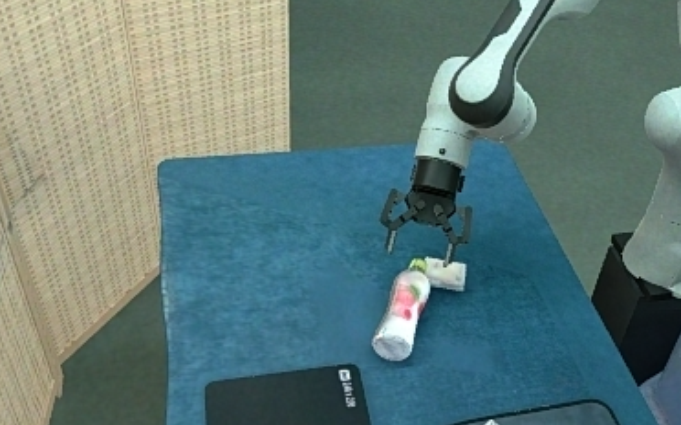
the white peach drink bottle at (399, 305) depth from viewpoint: 4.2 ft
distance from pixel (561, 376) to the white peach drink bottle at (399, 305): 1.0 ft
depth to pixel (235, 213): 5.1 ft
